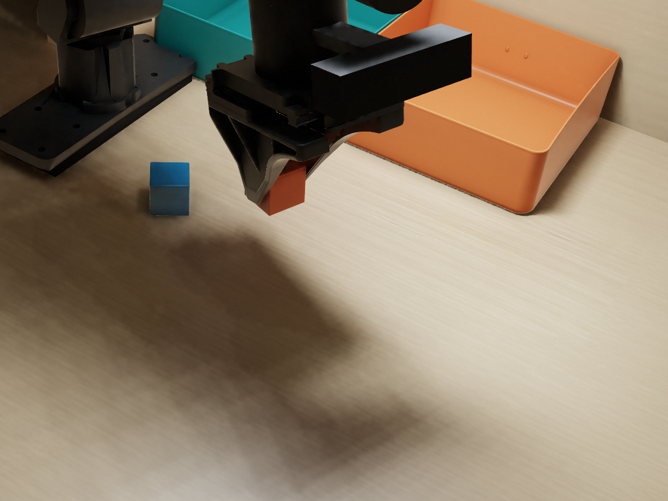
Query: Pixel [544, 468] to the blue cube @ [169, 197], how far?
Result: 33.8 centimetres
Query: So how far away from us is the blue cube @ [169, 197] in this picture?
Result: 80.4 centimetres
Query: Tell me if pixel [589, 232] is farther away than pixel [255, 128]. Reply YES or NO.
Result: YES
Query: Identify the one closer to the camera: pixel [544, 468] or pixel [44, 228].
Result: Pixel [544, 468]
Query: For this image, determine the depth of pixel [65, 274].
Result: 75.7 centimetres
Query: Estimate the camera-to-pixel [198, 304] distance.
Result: 74.7 centimetres
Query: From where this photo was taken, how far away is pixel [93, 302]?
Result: 73.8 centimetres
